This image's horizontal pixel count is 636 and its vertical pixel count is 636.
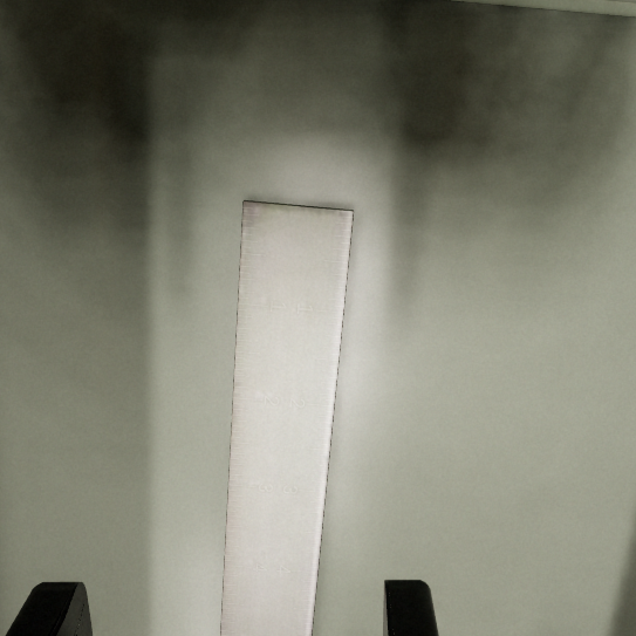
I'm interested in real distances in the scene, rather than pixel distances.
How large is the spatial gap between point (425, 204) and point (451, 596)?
0.11 metres

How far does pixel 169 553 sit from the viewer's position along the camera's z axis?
225mm

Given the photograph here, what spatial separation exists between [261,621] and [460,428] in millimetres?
80

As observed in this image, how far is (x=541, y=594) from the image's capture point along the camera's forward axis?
227 millimetres

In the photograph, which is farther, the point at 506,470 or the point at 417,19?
the point at 506,470

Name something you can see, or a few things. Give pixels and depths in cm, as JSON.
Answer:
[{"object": "metal ruler", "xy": [279, 277], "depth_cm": 19.4}]

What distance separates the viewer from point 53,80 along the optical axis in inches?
7.15

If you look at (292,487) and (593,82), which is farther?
(292,487)

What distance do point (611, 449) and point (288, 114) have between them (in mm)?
119

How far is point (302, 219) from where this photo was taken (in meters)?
0.19

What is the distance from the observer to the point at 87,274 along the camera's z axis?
0.20 meters

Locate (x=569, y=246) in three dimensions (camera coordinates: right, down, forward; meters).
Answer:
(0.060, -0.017, 0.191)

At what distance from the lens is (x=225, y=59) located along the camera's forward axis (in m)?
0.18

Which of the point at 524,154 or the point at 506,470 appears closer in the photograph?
the point at 524,154

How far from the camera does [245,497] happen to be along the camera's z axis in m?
0.21

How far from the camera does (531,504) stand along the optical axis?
8.53 inches

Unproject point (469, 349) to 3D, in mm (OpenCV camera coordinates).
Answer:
(38, 8, 202)

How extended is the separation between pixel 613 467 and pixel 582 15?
0.375 ft
